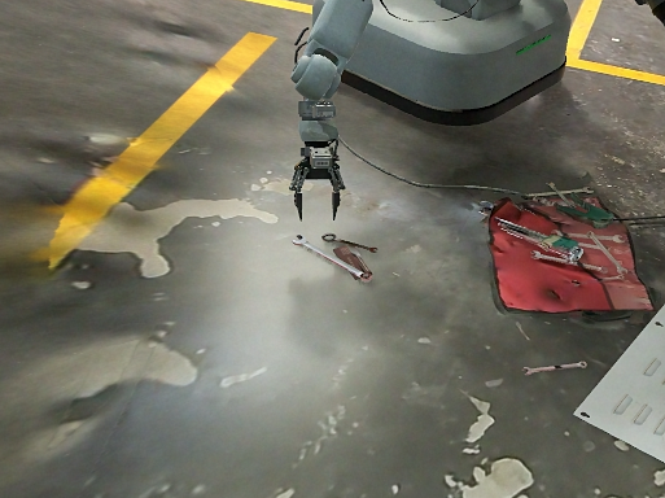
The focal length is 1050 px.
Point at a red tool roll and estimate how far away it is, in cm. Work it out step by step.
Position in the image: (525, 291)
Opposite edges: (490, 253), (636, 267)
Apparent span = √((636 − 490)² + (267 − 253)²) = 147 px
True span ≈ 32.1 cm
Depth = focal length × true span ÷ apparent span = 1050 × 32.1 ÷ 147 = 229.3 cm
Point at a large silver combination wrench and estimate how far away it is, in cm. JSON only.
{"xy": [303, 239], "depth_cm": 228.3}
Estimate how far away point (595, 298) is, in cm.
219.5
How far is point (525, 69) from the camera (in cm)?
273.6
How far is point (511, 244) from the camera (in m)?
2.334
